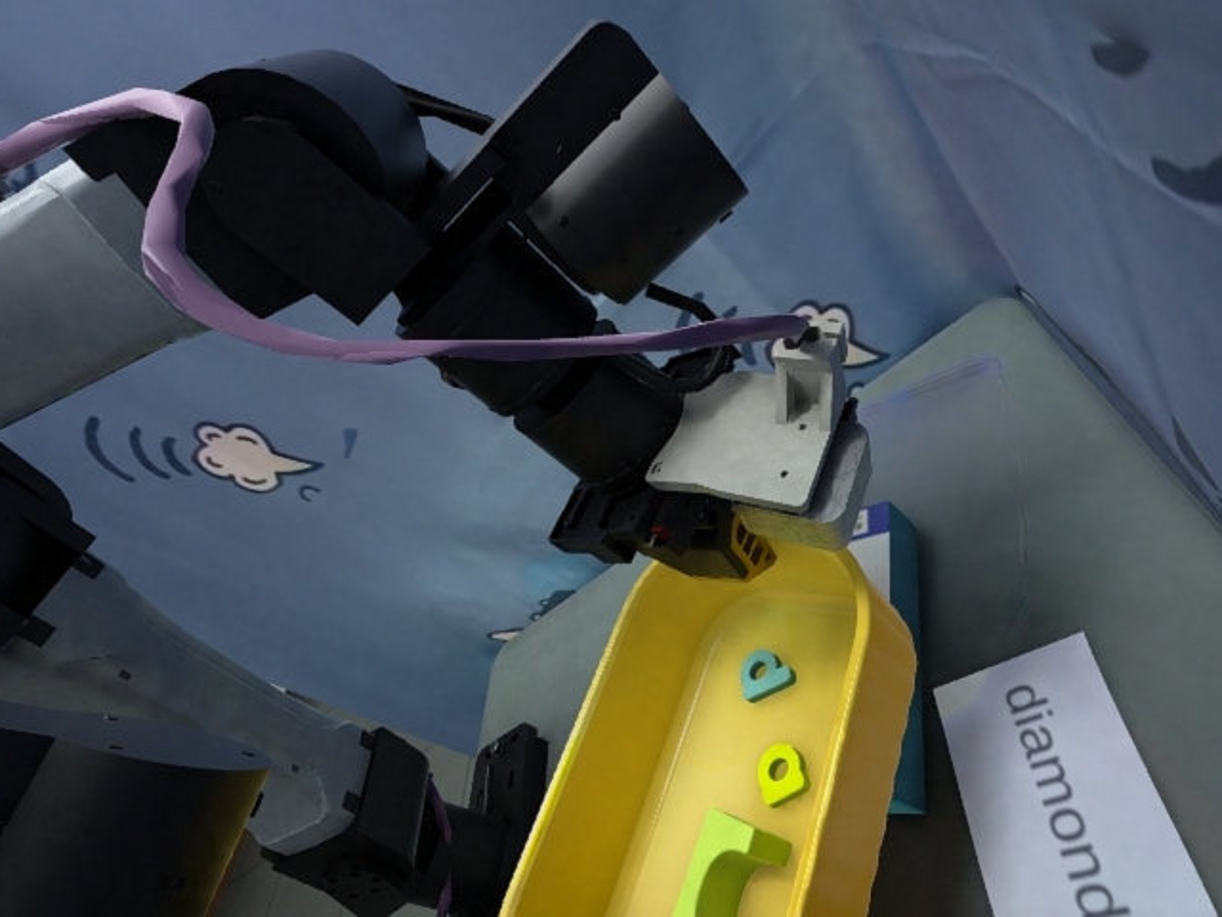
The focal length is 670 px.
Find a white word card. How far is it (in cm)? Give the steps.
Pixel: (1108, 851)
Opposite edges: (974, 841), (1149, 774)
Span in the image = √((1149 - 974)² + (841 - 774)²) = 187 px
True span ≈ 7.6 cm
Depth = focal length × true span / span in the image = 670 × 7.6 / 187 = 27.2 cm
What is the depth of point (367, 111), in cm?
19.1
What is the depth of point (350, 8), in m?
0.366
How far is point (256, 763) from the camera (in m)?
0.184
